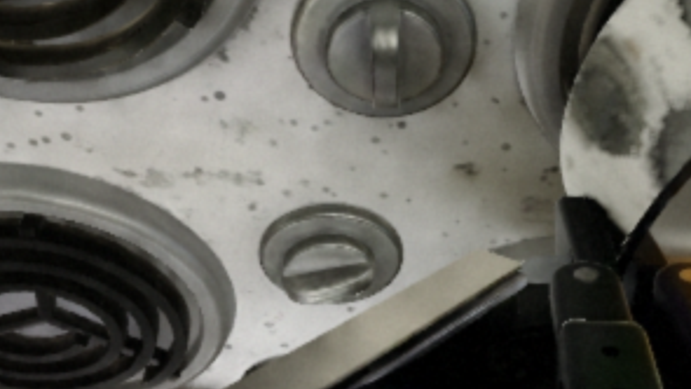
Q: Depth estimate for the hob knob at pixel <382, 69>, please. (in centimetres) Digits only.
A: 20.2
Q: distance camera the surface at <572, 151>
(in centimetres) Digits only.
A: 16.8
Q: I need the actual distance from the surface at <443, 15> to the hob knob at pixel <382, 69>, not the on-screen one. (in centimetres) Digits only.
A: 2.4
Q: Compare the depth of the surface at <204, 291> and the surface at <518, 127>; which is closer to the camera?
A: surface at <518, 127>
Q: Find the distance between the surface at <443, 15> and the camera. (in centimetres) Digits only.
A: 20.7
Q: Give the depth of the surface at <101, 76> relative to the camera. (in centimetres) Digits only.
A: 21.8
